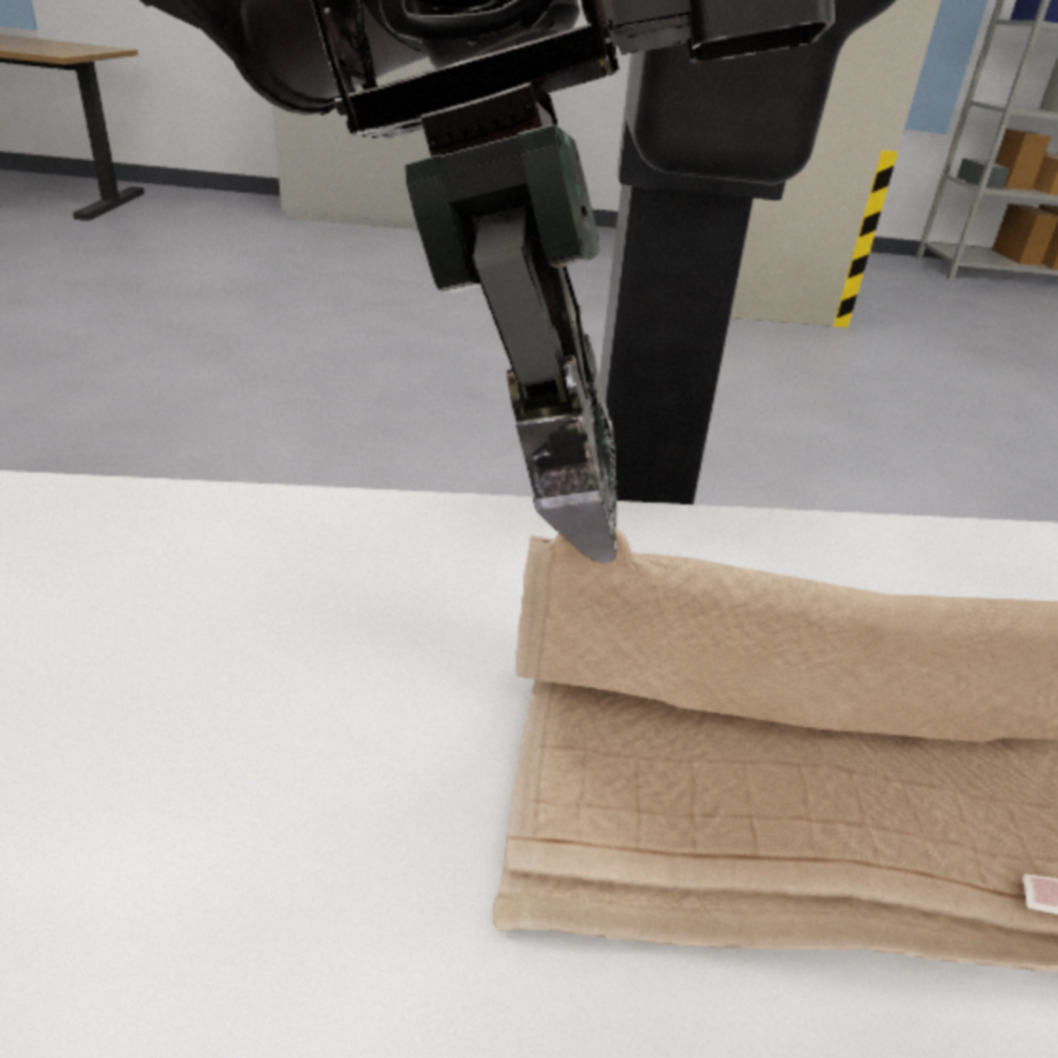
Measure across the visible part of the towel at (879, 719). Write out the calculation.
True size ≈ 15.9 cm
Edge pixels: (861, 948), (890, 593)
Size in pixels = sqrt((890 - 861)^2 + (948 - 593)^2) = 356 px
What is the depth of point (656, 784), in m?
0.417
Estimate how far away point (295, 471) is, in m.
2.105
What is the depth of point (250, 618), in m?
0.509
